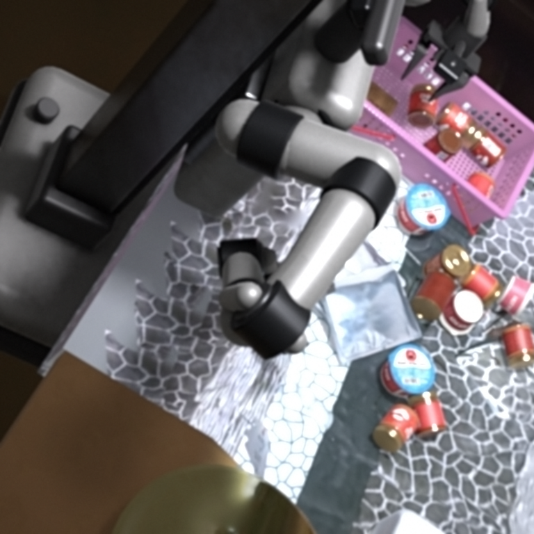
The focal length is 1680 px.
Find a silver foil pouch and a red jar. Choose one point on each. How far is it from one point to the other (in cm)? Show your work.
Silver foil pouch: at (366, 302), depth ≈ 265.8 cm
Red jar: at (521, 342), depth ≈ 276.5 cm
Offset in the image plane ≈ 26.6 cm
Depth offset = 276.5 - 265.8 = 10.7 cm
Distance = √(offset in the image plane² + depth offset²) = √(26.6² + 10.7²) = 28.7 cm
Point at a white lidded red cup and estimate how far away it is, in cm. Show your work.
Location: (466, 306)
Opposite edges: (447, 329), (475, 294)
Apparent span = √((475 - 447)² + (329 - 294)²) = 45 px
Actual span ≈ 7.3 cm
Distance = focal length × actual span / apparent span = 1680 × 7.3 / 45 = 272.5 cm
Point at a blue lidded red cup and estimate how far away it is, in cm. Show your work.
Location: (421, 197)
Opposite edges: (404, 229), (440, 193)
Apparent span = √((440 - 404)² + (229 - 193)²) = 51 px
Actual span ≈ 8.5 cm
Distance = focal length × actual span / apparent span = 1680 × 8.5 / 51 = 280.0 cm
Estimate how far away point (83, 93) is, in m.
2.868
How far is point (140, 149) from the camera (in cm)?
252.2
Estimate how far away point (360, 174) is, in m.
2.186
